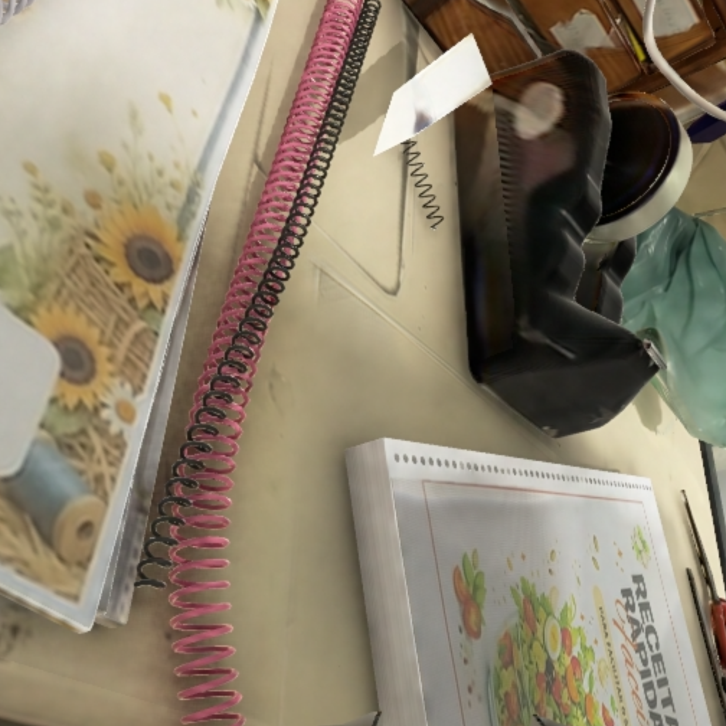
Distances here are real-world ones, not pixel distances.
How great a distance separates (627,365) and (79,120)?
0.28 meters

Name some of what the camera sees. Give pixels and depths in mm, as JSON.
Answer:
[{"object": "white strip", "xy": [415, 111], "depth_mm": 395}, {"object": "long pink coil", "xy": [221, 329], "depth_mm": 281}, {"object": "black tape dispenser", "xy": [552, 150], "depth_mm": 467}, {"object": "long black coil", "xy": [141, 576], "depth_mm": 225}]

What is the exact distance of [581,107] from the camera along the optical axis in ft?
1.55

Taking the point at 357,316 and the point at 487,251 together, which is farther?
the point at 487,251

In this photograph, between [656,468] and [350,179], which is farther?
[656,468]

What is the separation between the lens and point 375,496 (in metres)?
0.32

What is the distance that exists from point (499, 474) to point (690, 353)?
0.27m

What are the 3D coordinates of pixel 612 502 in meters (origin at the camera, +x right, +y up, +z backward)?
(0.136, -0.076, -0.491)

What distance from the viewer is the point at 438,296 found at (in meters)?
0.44

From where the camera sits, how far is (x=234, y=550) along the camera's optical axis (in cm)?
26.9

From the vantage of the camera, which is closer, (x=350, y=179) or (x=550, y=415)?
(x=350, y=179)

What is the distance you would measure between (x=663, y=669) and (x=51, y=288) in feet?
1.30

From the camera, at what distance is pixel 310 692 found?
0.28 m

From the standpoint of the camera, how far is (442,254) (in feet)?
1.50

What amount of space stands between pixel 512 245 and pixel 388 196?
0.230 feet

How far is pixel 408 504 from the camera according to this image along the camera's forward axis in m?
0.32

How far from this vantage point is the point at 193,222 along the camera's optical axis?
0.892 ft

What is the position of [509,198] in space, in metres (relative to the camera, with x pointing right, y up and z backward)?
(0.075, 0.085, -0.465)
